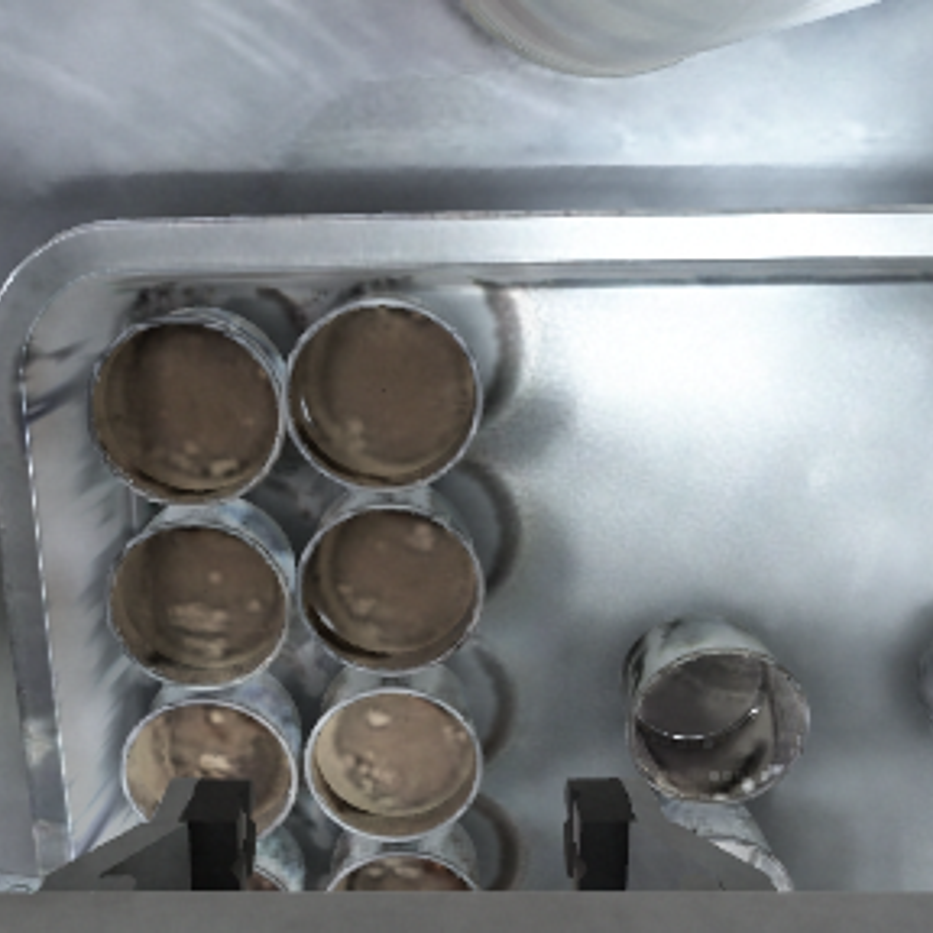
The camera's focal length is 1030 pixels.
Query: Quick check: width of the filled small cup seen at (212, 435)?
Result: 1.7 inches.
